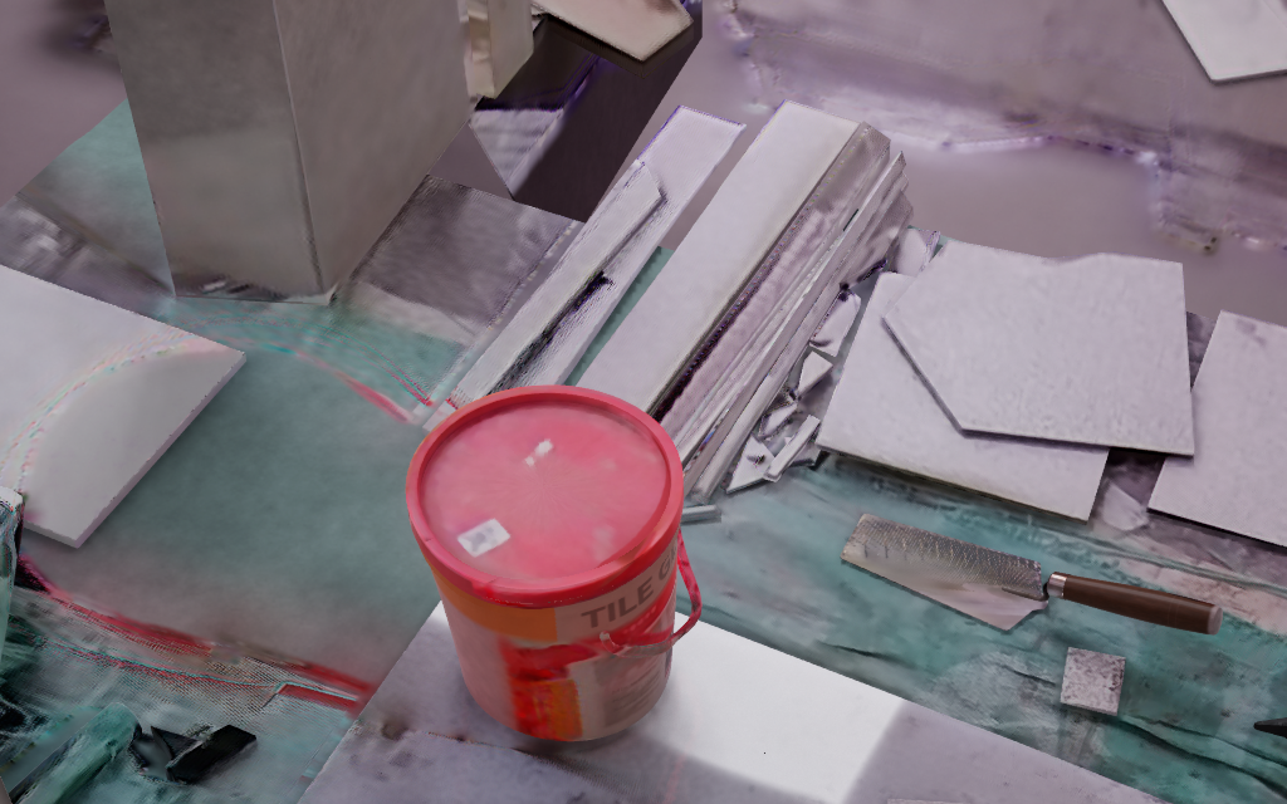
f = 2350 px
**Can you estimate how wide the white cut corner tile at pixel (1095, 376) actually is, in feet? Round it.**
1 ft

**how far away is the red lidded bucket at pixel (553, 672) from the camera in this shot
Report lengths in feet. Round it.**
7 ft

**how far away is the white cut corner tile at pixel (1095, 376) from the camera in this shot
Report lengths in feet. Round it.**
8 ft

